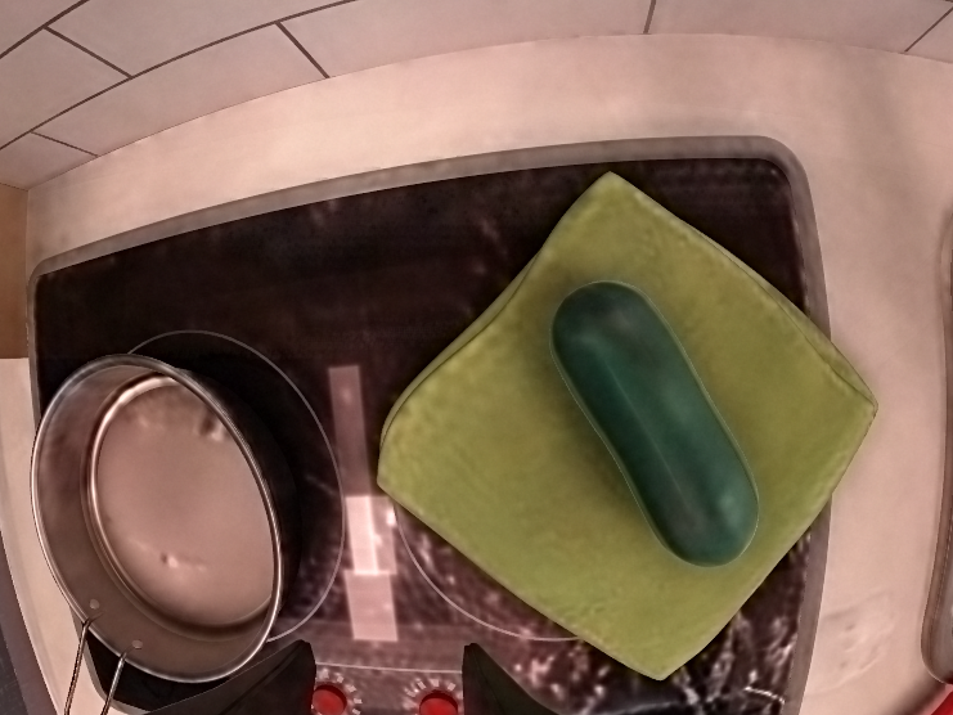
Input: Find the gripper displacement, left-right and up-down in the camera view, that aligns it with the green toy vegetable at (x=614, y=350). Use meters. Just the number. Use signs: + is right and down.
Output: 0.045, -0.058
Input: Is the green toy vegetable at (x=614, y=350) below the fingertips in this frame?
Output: no
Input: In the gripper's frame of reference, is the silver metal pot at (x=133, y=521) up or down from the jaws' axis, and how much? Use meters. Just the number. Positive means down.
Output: 0.022
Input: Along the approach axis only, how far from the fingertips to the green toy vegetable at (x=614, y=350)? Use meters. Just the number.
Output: 0.028
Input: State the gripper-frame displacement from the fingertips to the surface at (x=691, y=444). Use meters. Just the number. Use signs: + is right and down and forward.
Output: 0.061, -0.043, 0.017
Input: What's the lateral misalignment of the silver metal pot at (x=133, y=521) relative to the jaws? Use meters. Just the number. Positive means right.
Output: -0.094
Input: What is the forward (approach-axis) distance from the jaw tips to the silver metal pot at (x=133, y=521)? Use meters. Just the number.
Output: 0.059
